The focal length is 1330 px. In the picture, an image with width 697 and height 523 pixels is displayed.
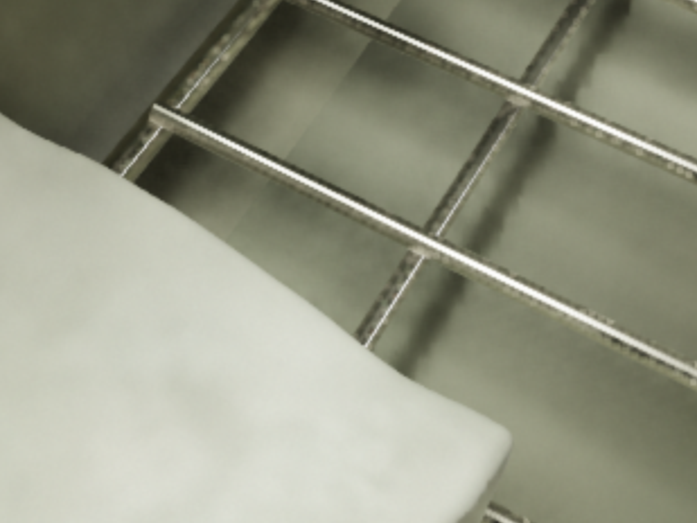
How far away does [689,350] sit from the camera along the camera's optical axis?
0.572ft

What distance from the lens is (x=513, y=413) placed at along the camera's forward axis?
168mm

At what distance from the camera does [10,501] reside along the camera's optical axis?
116mm

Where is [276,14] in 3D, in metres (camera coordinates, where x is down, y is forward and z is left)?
(-0.036, 0.191, 0.010)

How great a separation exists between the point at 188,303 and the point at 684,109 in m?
0.10

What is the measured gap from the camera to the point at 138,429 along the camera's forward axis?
12.0cm

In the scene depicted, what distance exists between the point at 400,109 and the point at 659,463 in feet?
0.20

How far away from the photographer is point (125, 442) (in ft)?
0.39

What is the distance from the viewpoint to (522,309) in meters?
0.17

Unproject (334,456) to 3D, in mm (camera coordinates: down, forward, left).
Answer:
(18, 121, 1)

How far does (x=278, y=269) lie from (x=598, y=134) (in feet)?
0.15

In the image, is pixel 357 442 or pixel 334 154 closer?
pixel 357 442

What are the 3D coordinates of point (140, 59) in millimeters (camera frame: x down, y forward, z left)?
(-27, 178, 28)

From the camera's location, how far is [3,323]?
0.13m

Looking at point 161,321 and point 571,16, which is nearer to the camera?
point 161,321

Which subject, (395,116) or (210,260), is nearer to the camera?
(210,260)

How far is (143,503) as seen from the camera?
117 millimetres

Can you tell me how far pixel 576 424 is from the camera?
0.17 m

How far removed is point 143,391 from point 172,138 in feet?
0.21

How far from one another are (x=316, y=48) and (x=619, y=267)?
0.174 ft
